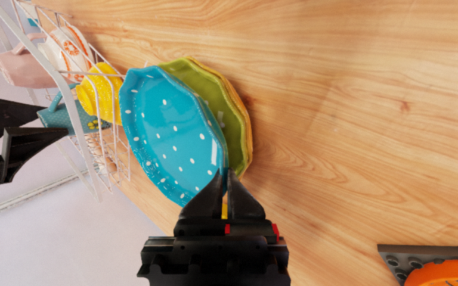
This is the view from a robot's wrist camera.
Which way must you shift to be aligned with the white wire dish rack at <31, 47>: left or right?
A) right
B) left
B)
I'd like the distance from the camera to the white wire dish rack at <31, 47>.
A) 22 cm
B) 96 cm
C) 200 cm
D) 46 cm
A)
Measure how far the white wire dish rack at <31, 47> sits above or below the gripper's centerline in the wrist view.
A) up: 16 cm
B) down: 16 cm
A)
